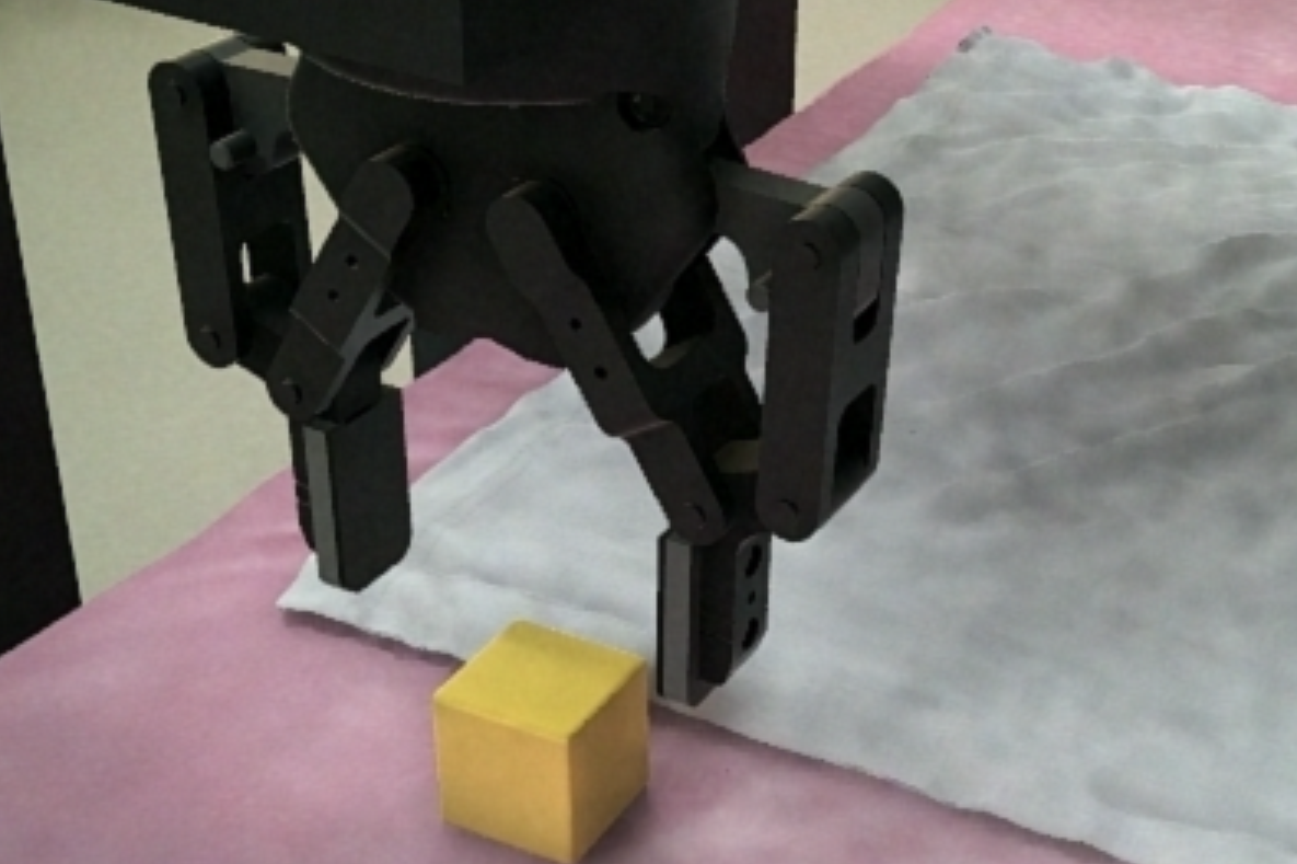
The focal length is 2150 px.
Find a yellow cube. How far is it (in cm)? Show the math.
Pixel: (582, 711)
Edges: (506, 843), (574, 637)
Size in pixels = √((574 − 506)² + (843 − 637)²) = 217 px
Physical size ≈ 4.3 cm
Distance = focal length × physical size ÷ size in pixels = 2150 × 4.3 ÷ 217 = 42.6 cm
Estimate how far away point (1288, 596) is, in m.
0.519
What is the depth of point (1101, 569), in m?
0.524
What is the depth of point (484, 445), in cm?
55.5
